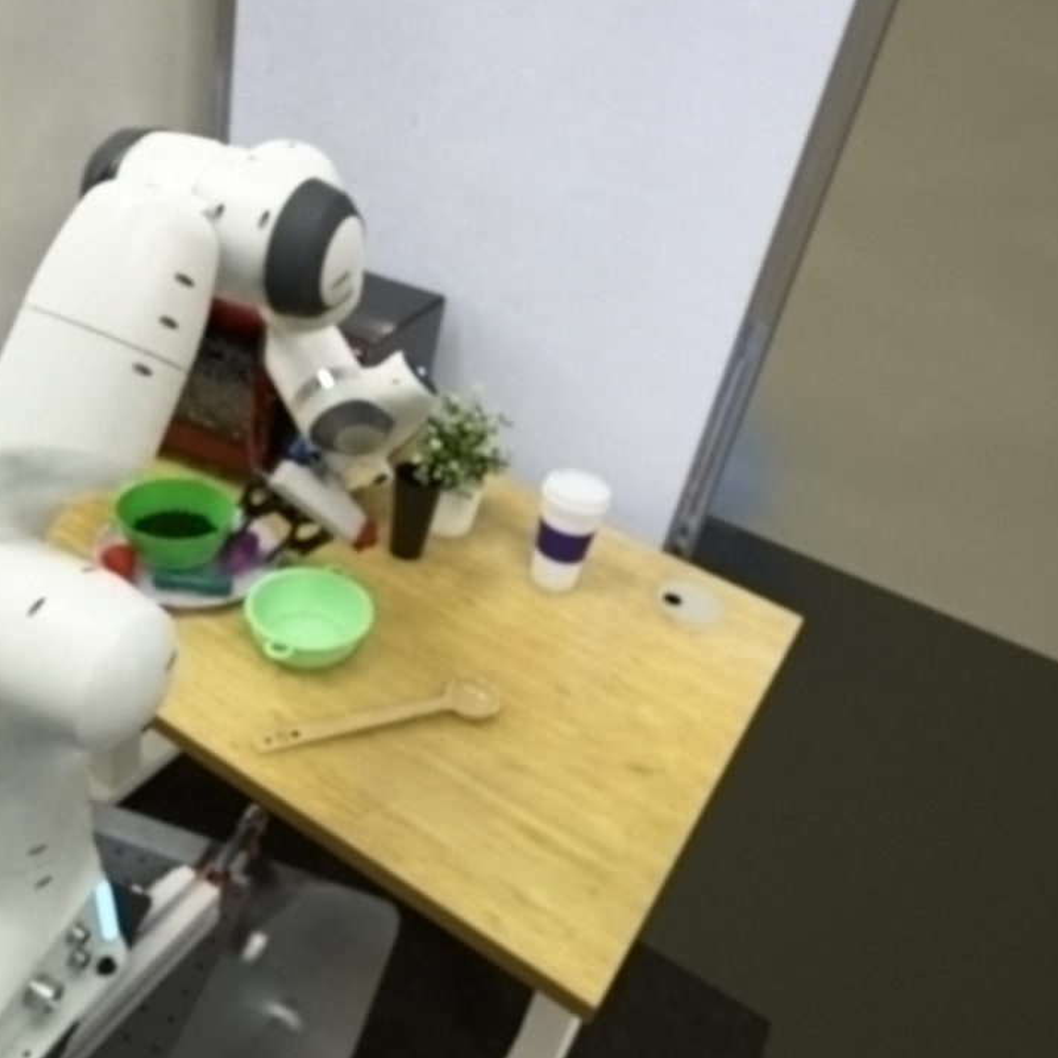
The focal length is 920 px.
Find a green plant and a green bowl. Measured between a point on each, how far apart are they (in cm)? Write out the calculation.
Green plant: pixel (457, 500), depth ≈ 139.4 cm
Green bowl: pixel (203, 547), depth ≈ 121.7 cm
Offset across the image ≈ 34.2 cm
Depth offset = 139.4 - 121.7 = 17.7 cm
Distance = √(offset across the image² + depth offset²) = √(34.2² + 17.7²) = 38.5 cm
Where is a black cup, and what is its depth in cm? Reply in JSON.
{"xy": [418, 501], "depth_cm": 130.2}
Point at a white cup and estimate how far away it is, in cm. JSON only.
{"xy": [556, 559], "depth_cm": 132.7}
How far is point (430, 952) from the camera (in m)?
1.708
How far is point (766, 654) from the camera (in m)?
1.321
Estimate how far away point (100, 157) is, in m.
0.668
